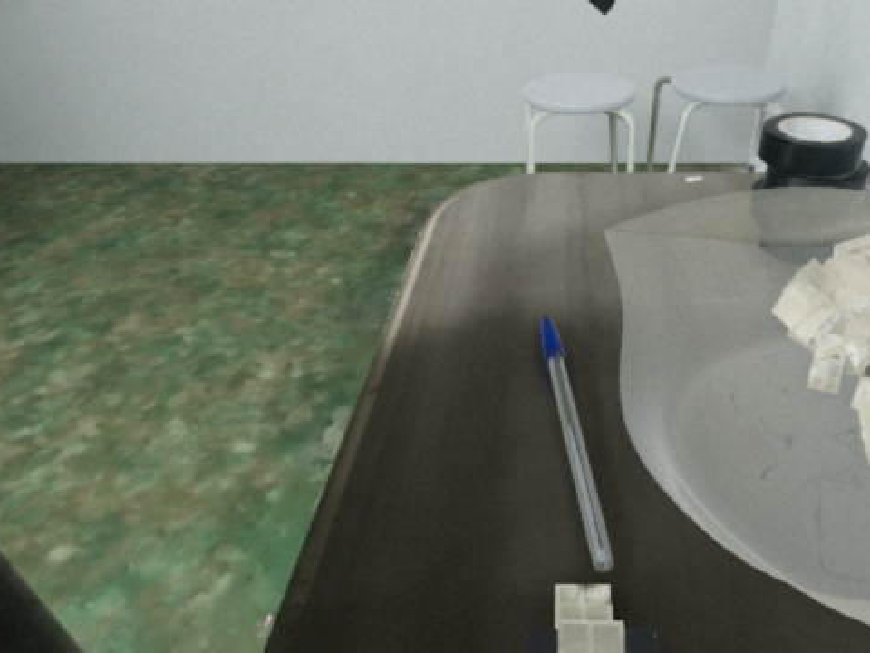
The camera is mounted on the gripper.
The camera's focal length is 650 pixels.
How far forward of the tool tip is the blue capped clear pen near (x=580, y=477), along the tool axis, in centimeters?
10.1 cm
